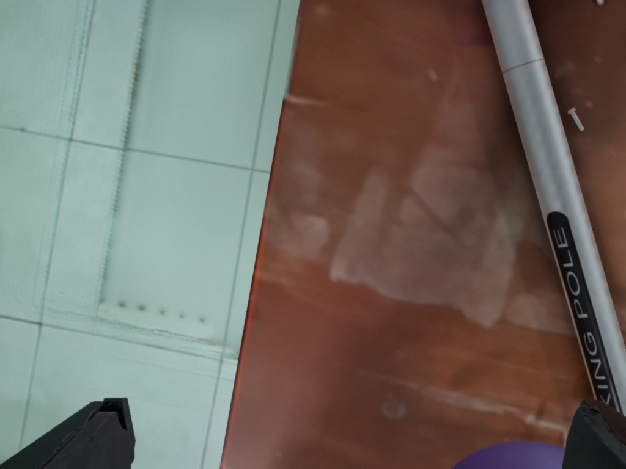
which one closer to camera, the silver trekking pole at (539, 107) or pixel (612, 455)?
The closer one is pixel (612, 455).
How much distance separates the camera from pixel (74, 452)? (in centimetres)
8.0 cm, roughly.
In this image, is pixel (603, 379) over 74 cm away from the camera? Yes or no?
No.
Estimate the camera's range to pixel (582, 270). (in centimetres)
Close to 29.6 cm.
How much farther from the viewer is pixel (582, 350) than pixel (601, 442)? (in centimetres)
22.6 cm farther.
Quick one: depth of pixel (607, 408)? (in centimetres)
The depth is 9.0 cm.
